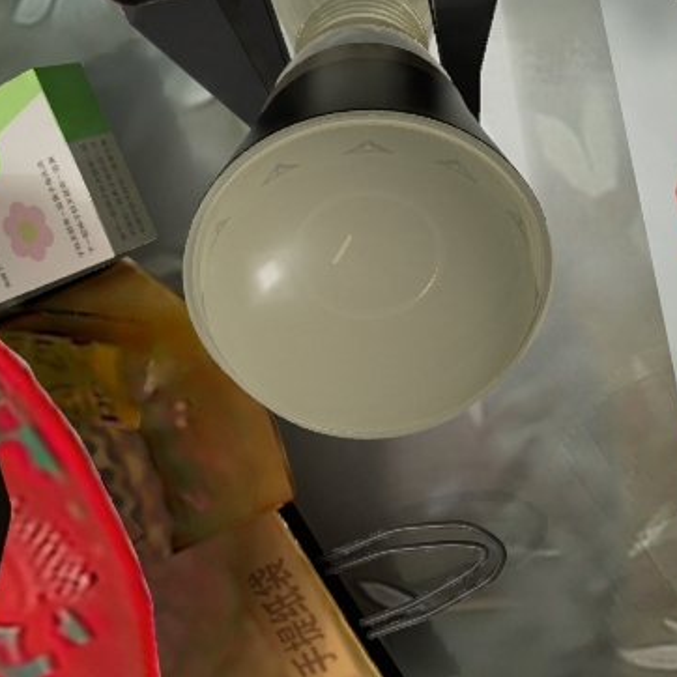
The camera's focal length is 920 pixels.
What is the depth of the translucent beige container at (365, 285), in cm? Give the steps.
True size ~ 5.1 cm
Opposite edges: (247, 391), (490, 147)
Size in the image = sqrt((490 - 247)**2 + (391 - 147)**2) = 344 px
Depth = focal length * true size / size in the image = 920 * 5.1 / 344 = 13.6 cm
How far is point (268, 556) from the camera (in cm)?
43.0
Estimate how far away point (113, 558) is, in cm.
34.1
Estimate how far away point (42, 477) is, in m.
0.345
